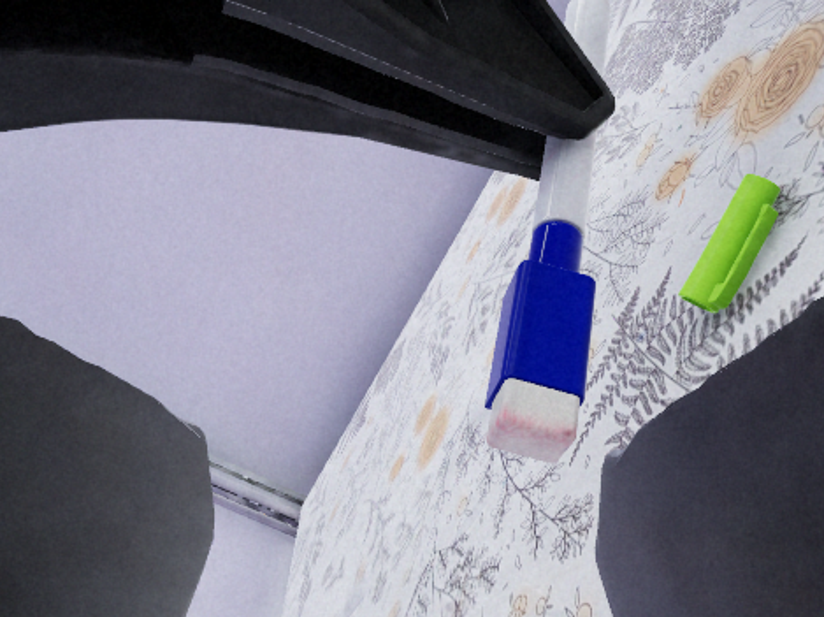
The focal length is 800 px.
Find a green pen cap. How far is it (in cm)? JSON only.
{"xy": [726, 264], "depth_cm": 23.8}
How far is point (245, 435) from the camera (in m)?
0.770
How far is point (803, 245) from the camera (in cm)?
21.9
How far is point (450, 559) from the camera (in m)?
0.351
